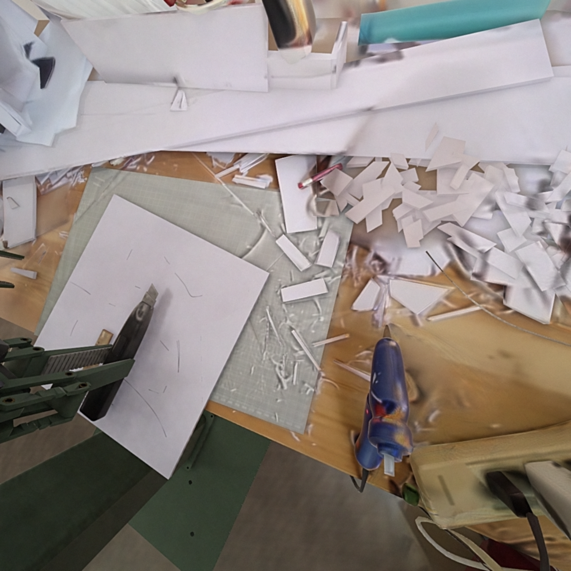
> From where the camera sits, does pixel (20, 96) lie nearer than pixel (405, 57)?
[A] Yes
[B] No
[B]
> what is distance of the black craft knife at (128, 345) to the camera
[A] 275mm
[B] 465mm
[A]
> In this image, which is closer: pixel (394, 21) or pixel (555, 255)?
[A] pixel (394, 21)
[B] pixel (555, 255)
[B]
> What's the distance to pixel (552, 196) from the camera position?
[A] 233mm
[B] 484mm
[A]
> Guess how far pixel (548, 247) is from the lens.
[A] 109mm
[B] 232mm
[C] 51mm
[D] 24mm
[B]
> How far off is pixel (259, 351) from whoever took this picture?
[A] 280mm
[B] 443mm
[C] 703mm
[D] 1113mm
[A]
> Length of the straight line joining pixel (405, 57) and the black craft knife at (128, 345)?
[A] 5231mm
[B] 2401mm
[C] 506mm
[D] 1102mm
[C]
